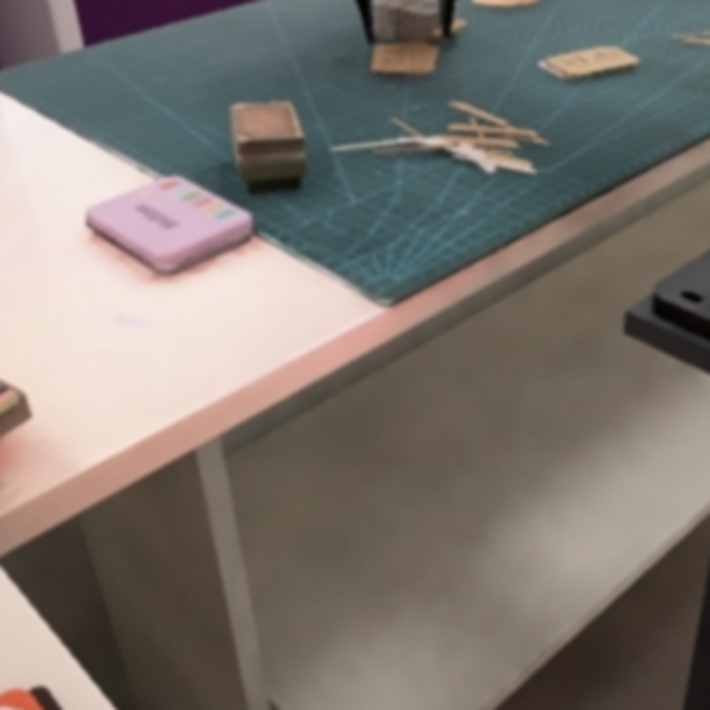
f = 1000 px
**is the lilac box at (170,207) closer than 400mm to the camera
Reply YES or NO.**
NO

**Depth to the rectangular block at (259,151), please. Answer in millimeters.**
The scene depth at the rectangular block at (259,151) is 539mm.

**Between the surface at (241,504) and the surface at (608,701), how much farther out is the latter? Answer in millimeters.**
The range offset of the surface at (608,701) beyond the surface at (241,504) is 255mm.

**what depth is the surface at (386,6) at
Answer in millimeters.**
The range from the camera to the surface at (386,6) is 756mm.

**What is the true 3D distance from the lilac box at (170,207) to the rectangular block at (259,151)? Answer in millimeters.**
The actual distance between the lilac box at (170,207) and the rectangular block at (259,151) is close to 56mm.

